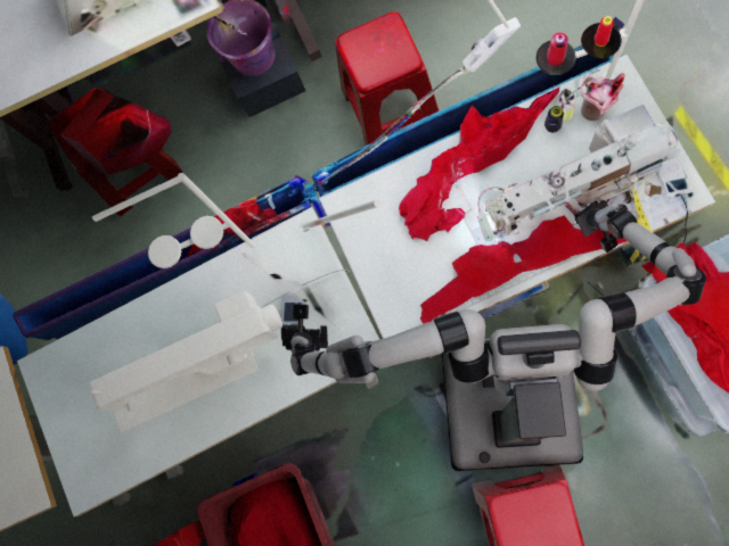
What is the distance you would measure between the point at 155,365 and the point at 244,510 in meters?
0.872

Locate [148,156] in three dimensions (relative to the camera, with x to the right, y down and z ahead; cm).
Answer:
(-86.1, -46.6, 308.3)

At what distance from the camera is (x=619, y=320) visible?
1747 mm

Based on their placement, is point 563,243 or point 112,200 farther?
point 112,200

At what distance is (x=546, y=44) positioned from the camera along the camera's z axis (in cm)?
222.2

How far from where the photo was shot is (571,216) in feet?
7.776

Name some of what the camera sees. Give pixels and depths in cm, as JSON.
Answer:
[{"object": "white sewing machine", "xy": [614, 155], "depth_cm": 217.7}]

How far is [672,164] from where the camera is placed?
2335 millimetres

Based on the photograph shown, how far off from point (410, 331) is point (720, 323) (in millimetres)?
1081

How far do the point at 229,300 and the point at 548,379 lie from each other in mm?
922

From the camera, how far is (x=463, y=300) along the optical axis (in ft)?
7.715

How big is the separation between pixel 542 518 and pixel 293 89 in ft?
6.690

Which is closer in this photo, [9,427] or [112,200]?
[9,427]

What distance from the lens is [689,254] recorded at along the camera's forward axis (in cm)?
239.9

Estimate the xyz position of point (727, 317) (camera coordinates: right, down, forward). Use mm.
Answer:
(1083, 134, 2307)

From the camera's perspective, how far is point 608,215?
2.138 m

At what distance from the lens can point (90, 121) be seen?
283.8 centimetres

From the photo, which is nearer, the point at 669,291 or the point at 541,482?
the point at 669,291
